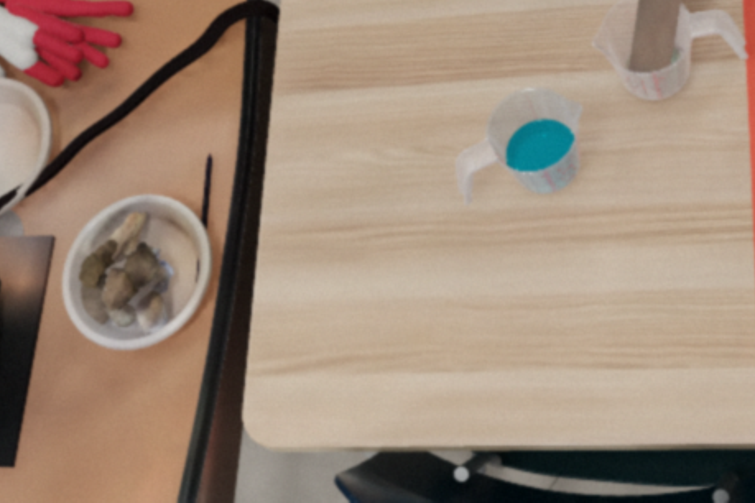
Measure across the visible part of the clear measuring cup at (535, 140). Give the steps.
True span ≈ 11.8 cm
Endpoints: (462, 151), (578, 135)
Span in pixels = √((578 - 462)² + (151 - 135)²) = 117 px
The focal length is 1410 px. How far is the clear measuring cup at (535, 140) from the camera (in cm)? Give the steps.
Distance from the camera = focal length · true span / span in pixels = 1410 · 11.8 / 117 = 142.2 cm
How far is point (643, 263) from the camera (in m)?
1.410
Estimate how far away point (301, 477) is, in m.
2.202
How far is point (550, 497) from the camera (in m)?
1.538
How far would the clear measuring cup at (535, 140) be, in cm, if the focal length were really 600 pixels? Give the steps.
Distance from the camera = focal length · true span / span in pixels = 600 · 11.8 / 117 = 60.5 cm
